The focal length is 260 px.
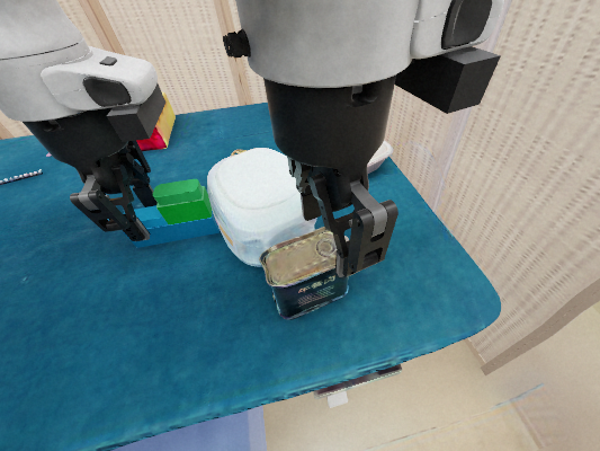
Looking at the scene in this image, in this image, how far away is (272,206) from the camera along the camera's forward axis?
0.31m

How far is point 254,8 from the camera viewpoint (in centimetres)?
10.2

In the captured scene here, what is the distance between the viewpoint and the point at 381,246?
0.17 m

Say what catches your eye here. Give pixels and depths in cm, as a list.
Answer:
- green block [176, 194]: 35.0 cm

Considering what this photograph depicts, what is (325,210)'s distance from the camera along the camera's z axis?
7.24 inches

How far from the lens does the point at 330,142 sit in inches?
5.44

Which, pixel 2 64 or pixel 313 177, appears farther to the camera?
pixel 2 64

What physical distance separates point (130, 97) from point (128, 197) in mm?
123

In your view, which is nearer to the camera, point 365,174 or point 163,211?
point 365,174

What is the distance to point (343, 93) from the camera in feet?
0.39

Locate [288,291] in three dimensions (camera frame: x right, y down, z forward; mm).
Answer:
(-10, 67, 261)

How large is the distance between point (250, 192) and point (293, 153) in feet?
0.59

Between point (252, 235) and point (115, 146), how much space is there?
6.74 inches

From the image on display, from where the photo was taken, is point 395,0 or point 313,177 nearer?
point 395,0

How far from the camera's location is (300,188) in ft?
0.83

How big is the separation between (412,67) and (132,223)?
347 millimetres

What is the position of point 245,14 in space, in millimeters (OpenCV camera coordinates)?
(-22, -88, 109)

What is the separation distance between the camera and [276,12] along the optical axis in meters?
0.10
